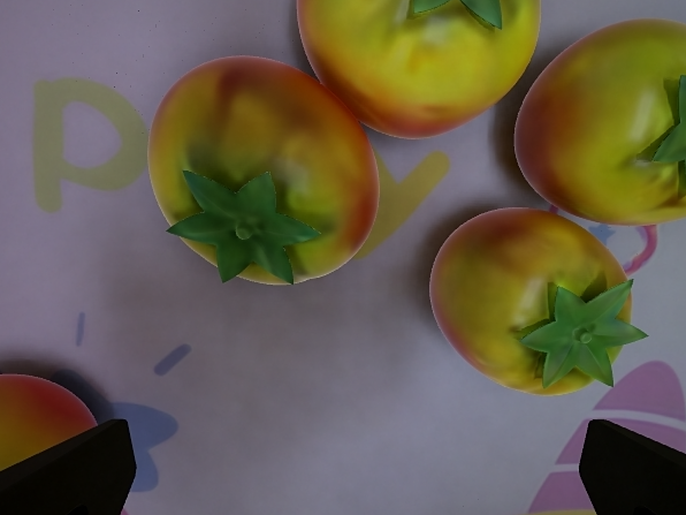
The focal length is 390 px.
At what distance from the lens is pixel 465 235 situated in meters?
0.14

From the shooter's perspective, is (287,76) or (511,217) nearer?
(287,76)

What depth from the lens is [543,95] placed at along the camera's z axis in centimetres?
13.2

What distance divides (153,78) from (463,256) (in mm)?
135

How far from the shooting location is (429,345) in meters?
0.19

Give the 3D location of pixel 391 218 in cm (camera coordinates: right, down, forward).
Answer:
(2.2, -1.7, 17.2)

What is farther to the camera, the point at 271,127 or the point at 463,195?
the point at 463,195

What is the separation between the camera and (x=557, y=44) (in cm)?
15.8

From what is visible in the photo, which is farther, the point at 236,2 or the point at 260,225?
the point at 236,2

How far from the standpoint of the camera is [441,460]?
212mm

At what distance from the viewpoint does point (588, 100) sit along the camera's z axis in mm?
118

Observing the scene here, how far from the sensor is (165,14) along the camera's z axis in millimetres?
142

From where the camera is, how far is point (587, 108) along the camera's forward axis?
119 mm

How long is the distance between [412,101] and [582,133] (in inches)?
2.25

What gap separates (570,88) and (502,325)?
0.08 meters

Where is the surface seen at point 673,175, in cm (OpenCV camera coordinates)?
(10.2, -2.5, 11.9)

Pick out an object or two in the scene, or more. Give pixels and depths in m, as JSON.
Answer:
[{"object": "red yellow tomato", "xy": [536, 331], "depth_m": 0.124}]

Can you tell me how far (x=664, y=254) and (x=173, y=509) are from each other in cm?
28.1
